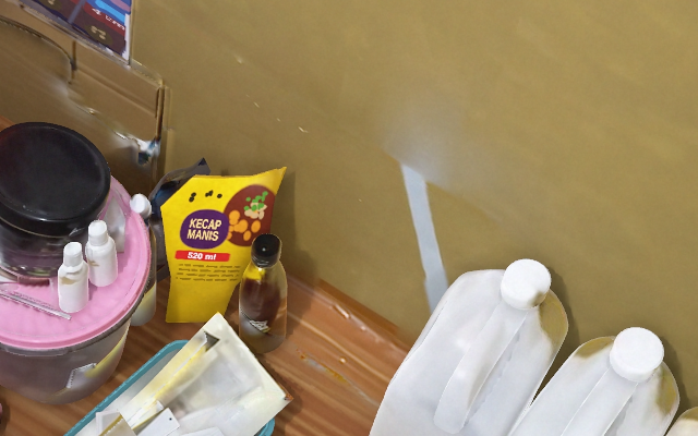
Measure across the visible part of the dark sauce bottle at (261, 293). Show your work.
Actual size ~ 5.1 cm
Endpoints: (239, 293), (286, 293)
Size in pixels = 286 - 239 = 47 px
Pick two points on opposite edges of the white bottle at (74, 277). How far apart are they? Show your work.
Actual size ~ 3.1 cm
Endpoints: (58, 277), (88, 277)
Size in pixels = 88 - 58 = 30 px
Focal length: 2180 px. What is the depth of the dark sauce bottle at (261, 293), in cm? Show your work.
Depth = focal length * actual size / size in pixels = 2180 * 5.1 / 47 = 236.6 cm
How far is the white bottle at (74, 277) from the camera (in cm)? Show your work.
Depth = focal length * actual size / size in pixels = 2180 * 3.1 / 30 = 225.3 cm
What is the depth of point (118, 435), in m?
2.307
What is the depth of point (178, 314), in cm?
243.2
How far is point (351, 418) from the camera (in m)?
2.422
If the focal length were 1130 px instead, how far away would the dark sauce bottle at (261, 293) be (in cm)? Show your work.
Depth = focal length * actual size / size in pixels = 1130 * 5.1 / 47 = 122.6 cm
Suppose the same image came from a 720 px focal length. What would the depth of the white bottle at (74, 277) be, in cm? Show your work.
Depth = focal length * actual size / size in pixels = 720 * 3.1 / 30 = 74.4 cm
